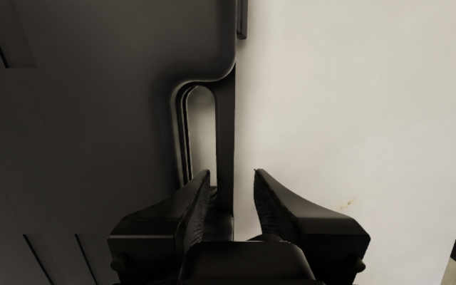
In which direction and by how much should the end effector translate sideways to align with pixel x=455, y=46?
1) left 182 millimetres 2) right 182 millimetres
2

How far off is pixel x=444, y=110 from whoever took this picture?
1) 69 millimetres 2) 152 millimetres
2

How far to the side of the end effector does pixel x=350, y=189 lie?
1) right 131 millimetres 2) left 131 millimetres
1

Would the gripper have to move left or right to meet pixel x=444, y=110?
1) left 2) right
2

In the direction the gripper is pointing, how far off is pixel x=350, y=189?
1) 17 millimetres 2) 28 millimetres 3) 79 millimetres 4) 47 millimetres
4

